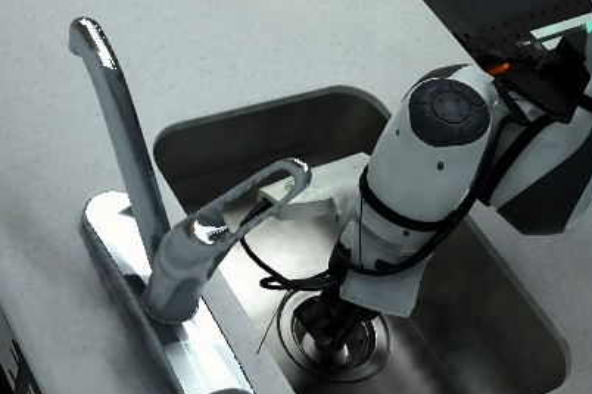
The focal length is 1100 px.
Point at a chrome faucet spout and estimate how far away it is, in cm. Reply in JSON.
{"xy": [114, 91], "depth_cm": 87.0}
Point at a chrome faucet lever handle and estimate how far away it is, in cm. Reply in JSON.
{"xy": [183, 266], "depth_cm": 81.9}
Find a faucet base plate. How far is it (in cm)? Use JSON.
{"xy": [206, 388], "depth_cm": 84.2}
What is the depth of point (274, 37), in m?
1.170
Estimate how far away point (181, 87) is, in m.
1.077
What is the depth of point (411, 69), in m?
1.200
